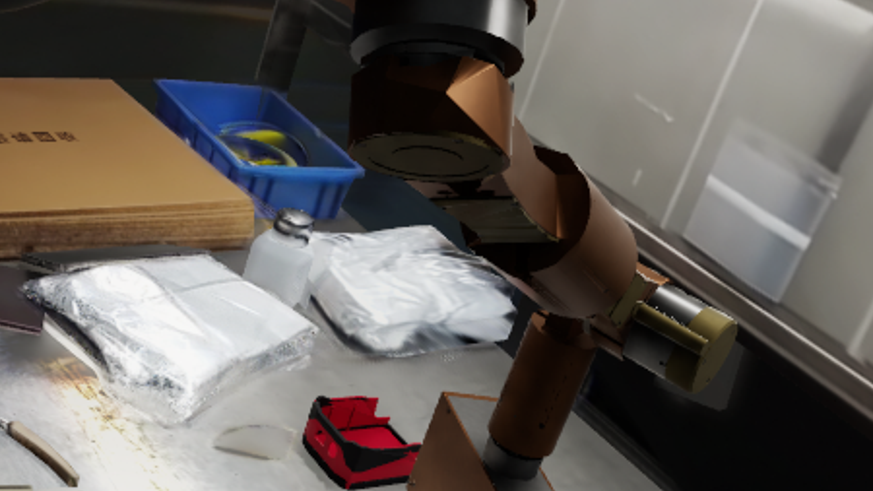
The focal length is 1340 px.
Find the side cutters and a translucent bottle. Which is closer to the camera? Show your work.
Side cutters: at (41, 449), depth ≈ 104.0 cm
Translucent bottle: at (264, 259), depth ≈ 133.4 cm
Compare the depths: 104.0 < 133.4
Answer: side cutters
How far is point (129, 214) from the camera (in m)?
1.362
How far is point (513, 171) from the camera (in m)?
0.509
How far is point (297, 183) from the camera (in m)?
1.552
